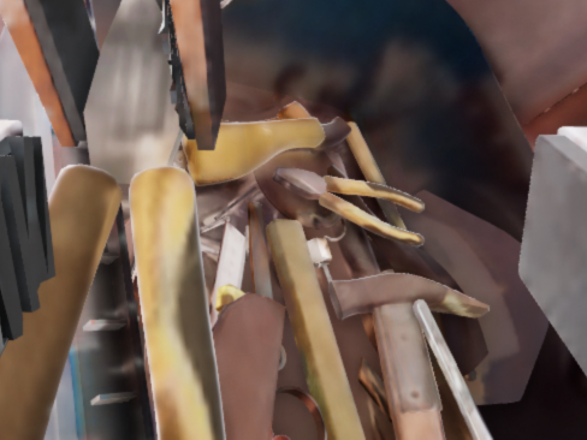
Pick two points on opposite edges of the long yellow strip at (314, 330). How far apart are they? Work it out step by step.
Actual size: about 2.7 cm
Edge pixels: (294, 337), (331, 326)
Size in the image = sqrt((331 - 294)^2 + (337 - 326)^2) = 39 px
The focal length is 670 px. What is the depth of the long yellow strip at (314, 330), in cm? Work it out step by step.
Distance from the camera = focal length * actual size / size in the image = 670 * 2.7 / 39 = 46.4 cm
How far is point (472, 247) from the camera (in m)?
0.53
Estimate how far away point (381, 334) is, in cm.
47.2
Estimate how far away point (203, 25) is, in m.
0.13
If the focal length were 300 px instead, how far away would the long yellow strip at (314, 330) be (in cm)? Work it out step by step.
Distance from the camera = focal length * actual size / size in the image = 300 * 2.7 / 39 = 20.8 cm
